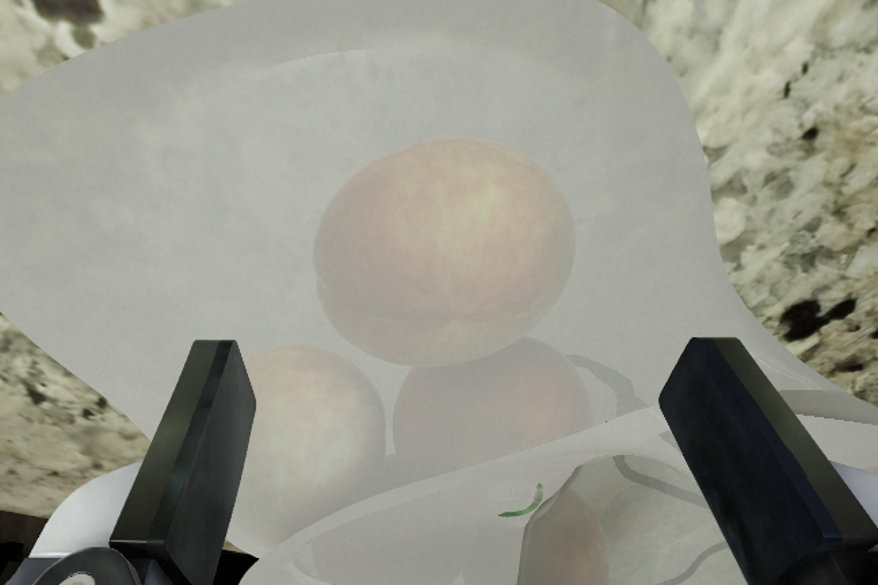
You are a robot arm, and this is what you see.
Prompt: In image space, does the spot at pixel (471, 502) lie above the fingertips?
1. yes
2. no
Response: 2.

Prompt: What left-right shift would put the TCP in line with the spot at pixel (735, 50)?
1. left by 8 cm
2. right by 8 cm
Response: 2.

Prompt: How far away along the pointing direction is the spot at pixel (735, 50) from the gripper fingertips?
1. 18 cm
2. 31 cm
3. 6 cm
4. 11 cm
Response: 3.

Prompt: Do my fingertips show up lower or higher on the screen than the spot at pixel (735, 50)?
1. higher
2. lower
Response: 2.

